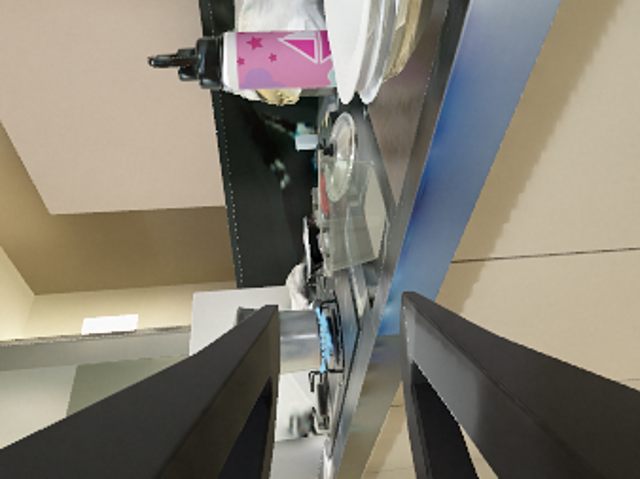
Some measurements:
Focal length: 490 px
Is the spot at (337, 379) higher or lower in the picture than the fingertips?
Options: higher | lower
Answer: lower
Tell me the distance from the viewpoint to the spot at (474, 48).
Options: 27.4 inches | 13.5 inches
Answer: 13.5 inches
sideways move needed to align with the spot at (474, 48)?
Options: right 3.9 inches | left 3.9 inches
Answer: right 3.9 inches
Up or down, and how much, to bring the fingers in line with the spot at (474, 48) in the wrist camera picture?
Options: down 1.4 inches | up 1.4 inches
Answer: up 1.4 inches
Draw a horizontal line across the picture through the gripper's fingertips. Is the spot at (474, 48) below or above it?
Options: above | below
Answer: above
